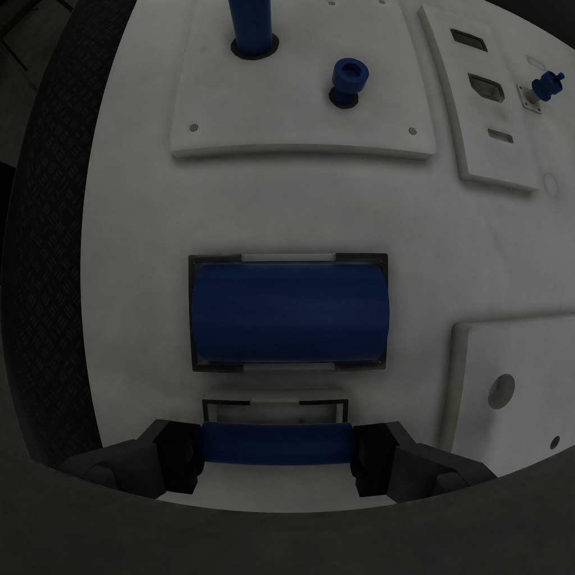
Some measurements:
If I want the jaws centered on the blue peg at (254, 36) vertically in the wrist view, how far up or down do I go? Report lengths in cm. The vertical component of the blue peg at (254, 36)'s offset from the gripper axis, in the wrist image, is 15.3 centimeters up.
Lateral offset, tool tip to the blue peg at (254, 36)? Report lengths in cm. With respect to the gripper tips, the lateral displacement of the blue peg at (254, 36) is 1.0 centimeters left.
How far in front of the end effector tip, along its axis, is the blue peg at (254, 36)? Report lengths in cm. The forward offset of the blue peg at (254, 36) from the gripper's fingertips along the gripper's axis is 0.8 centimeters.
